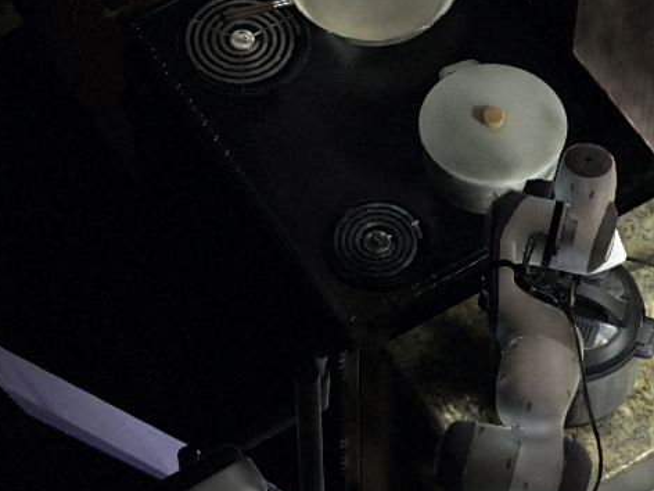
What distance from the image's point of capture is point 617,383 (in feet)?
13.178

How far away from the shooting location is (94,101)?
17.394 ft

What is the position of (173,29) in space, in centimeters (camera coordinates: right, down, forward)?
(-27.0, -37.9, 451.1)

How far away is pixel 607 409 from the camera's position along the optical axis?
407.5cm

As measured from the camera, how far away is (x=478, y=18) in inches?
177.75

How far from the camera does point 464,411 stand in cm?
414.7

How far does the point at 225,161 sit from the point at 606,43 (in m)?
0.891

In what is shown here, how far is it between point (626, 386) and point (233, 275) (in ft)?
2.845

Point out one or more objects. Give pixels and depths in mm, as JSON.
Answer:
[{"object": "pot lid", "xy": [503, 136], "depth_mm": 4212}, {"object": "rounded rectangular box", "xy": [216, 484], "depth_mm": 3760}]

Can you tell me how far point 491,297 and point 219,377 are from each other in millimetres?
1709

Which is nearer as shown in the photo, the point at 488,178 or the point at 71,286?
the point at 488,178

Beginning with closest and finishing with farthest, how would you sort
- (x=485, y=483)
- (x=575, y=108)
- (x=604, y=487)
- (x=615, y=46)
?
(x=485, y=483), (x=615, y=46), (x=604, y=487), (x=575, y=108)

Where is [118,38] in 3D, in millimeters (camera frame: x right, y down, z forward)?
(-397, -395, 4884)

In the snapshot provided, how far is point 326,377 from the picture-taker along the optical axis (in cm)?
393.5

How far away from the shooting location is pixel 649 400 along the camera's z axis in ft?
13.628

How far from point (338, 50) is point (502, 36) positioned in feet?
0.945

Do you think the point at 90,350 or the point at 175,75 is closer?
the point at 175,75

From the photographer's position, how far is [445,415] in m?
4.144
